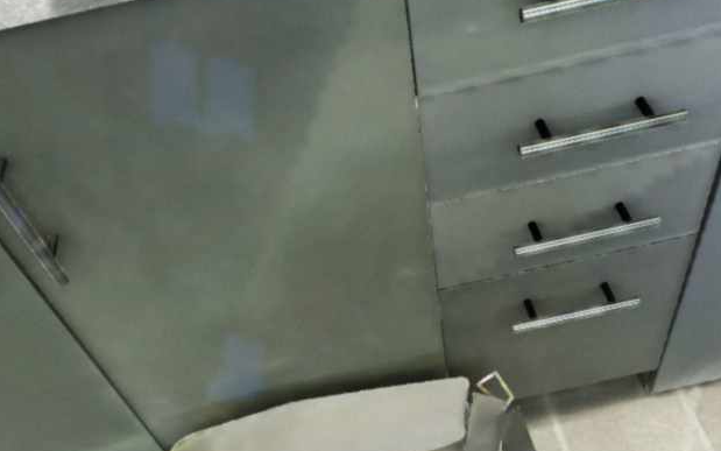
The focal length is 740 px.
I'm wondering how far the drawer @ (568, 220) is from the point at (439, 372). 11.6 inches.
Hey, which is nearer the camera, the drawer @ (568, 220) or the point at (86, 19)? The point at (86, 19).
what depth is the point at (650, 432) at 43.6 inches.
Which of the point at (346, 21) or the point at (672, 417) is the shorter distance from the camera? The point at (346, 21).
how far past the point at (633, 131) is the point at (536, 375), depth-wise 14.4 inches.
Depth reading at the point at (439, 372)? 38.6 inches.
